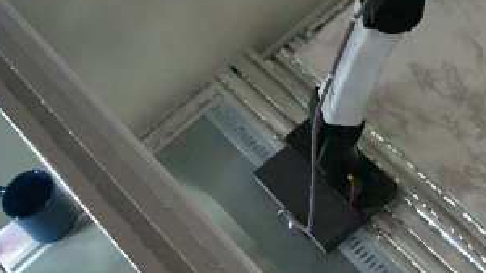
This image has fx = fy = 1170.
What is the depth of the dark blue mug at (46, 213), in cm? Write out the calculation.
True size ~ 11.7 cm
Edges: (12, 179), (67, 234)
Apparent size = sqrt((67 - 12)**2 + (234 - 179)**2) = 78 px
Distance = focal length * true size / apparent size = 1170 * 11.7 / 78 = 175.5 cm
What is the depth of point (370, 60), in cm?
150.8
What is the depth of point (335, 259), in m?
1.688
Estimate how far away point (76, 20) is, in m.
1.653
